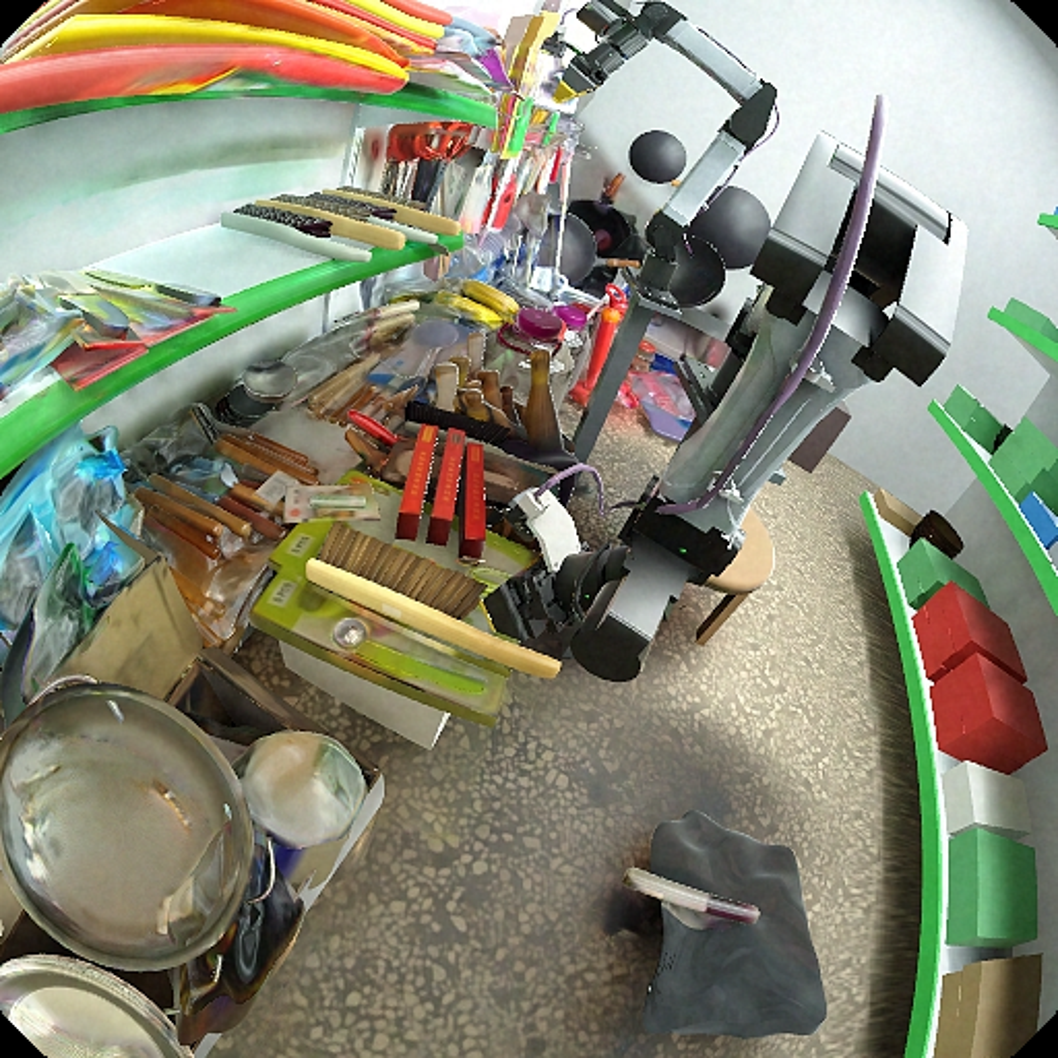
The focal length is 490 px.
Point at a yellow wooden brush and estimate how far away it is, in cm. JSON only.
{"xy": [379, 573], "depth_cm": 56.9}
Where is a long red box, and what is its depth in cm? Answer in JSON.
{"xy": [472, 474], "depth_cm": 71.1}
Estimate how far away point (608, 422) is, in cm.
150.9
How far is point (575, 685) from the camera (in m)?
0.835
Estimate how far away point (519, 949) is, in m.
0.500
